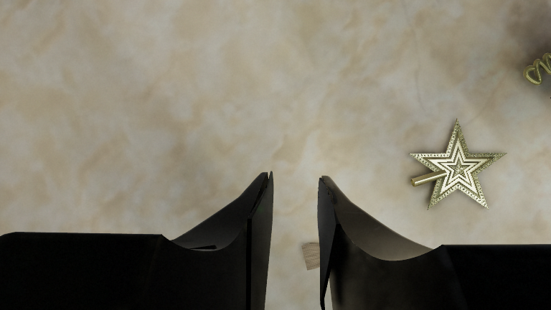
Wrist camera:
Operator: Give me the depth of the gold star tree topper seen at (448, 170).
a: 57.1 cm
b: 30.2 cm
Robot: b
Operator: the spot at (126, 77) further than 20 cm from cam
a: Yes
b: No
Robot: a
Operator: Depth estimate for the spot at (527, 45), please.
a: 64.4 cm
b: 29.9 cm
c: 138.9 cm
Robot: b
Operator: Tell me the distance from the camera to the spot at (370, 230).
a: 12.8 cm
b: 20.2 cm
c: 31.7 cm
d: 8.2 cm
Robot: d
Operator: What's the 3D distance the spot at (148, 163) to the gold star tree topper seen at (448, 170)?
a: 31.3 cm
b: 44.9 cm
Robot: a
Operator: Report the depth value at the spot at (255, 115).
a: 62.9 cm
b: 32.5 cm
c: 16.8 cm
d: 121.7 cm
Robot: b
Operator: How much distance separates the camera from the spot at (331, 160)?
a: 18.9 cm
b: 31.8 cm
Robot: b
